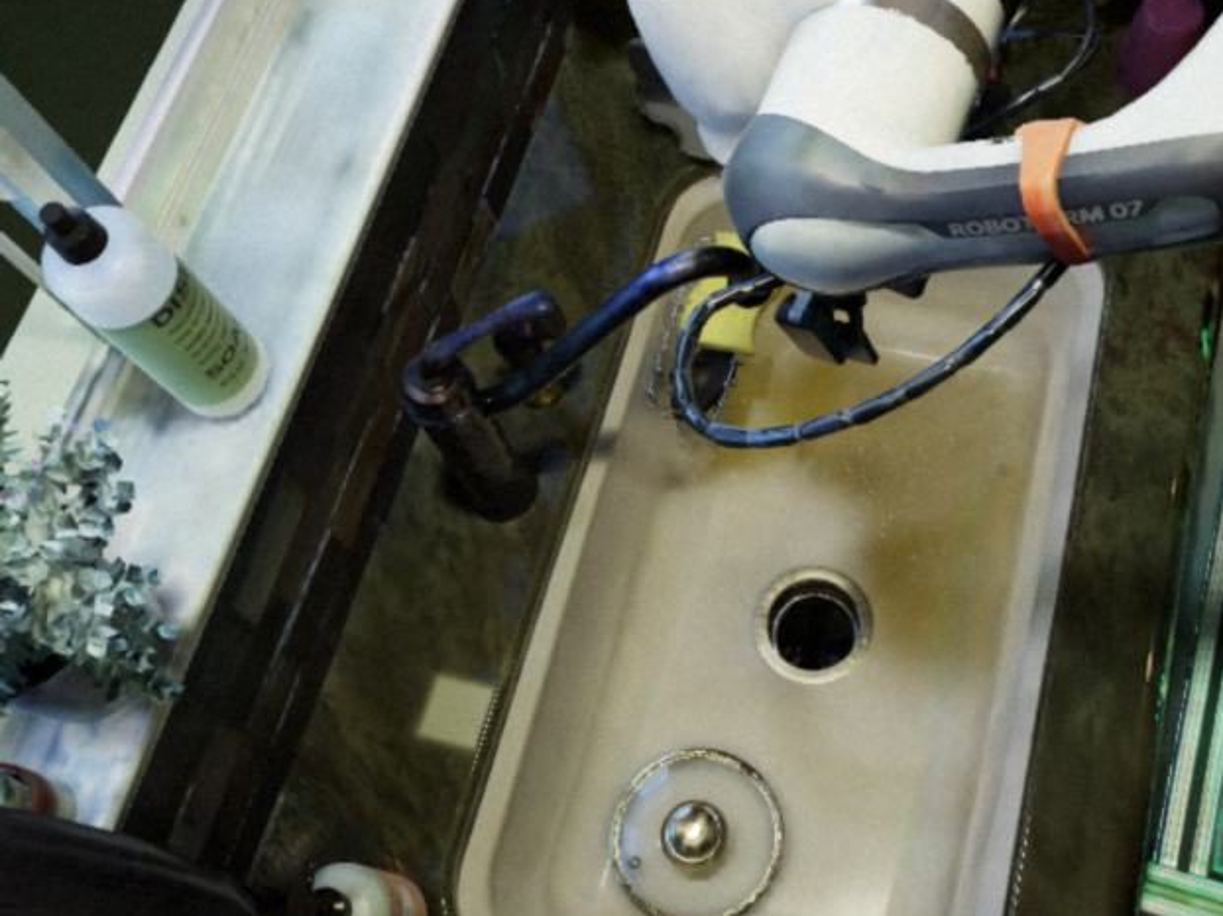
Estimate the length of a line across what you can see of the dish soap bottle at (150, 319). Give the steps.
Real size: about 6.2 cm
Endpoints: (120, 350), (195, 275)
Apparent size = sqrt((195 - 120)^2 + (350 - 275)^2) = 106 px
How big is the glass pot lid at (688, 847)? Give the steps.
Real size: about 15.5 cm
Endpoints: (633, 903), (760, 775)
Apparent size = sqrt((760 - 633)^2 + (903 - 775)^2) = 180 px
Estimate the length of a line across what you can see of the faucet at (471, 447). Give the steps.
Real size: about 4.9 cm
Endpoints: (448, 463), (502, 428)
Apparent size = sqrt((502 - 448)^2 + (463 - 428)^2) = 64 px
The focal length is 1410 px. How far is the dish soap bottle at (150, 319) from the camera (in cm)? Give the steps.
Distance = focal length * real size / apparent size = 1410 * 6.2 / 106 = 82.5 cm
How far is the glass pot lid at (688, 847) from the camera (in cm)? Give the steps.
Distance = focal length * real size / apparent size = 1410 * 15.5 / 180 = 121.4 cm
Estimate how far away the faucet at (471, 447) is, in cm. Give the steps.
Distance = focal length * real size / apparent size = 1410 * 4.9 / 64 = 108.0 cm
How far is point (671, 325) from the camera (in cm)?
131.7
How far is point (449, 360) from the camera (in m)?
0.97
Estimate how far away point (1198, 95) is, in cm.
54.3
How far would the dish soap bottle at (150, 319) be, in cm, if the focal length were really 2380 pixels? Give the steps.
Distance = focal length * real size / apparent size = 2380 * 6.2 / 106 = 139.2 cm
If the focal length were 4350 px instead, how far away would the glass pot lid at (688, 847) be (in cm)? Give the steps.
Distance = focal length * real size / apparent size = 4350 * 15.5 / 180 = 374.6 cm
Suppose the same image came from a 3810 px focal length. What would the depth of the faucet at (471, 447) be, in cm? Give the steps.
Distance = focal length * real size / apparent size = 3810 * 4.9 / 64 = 291.7 cm
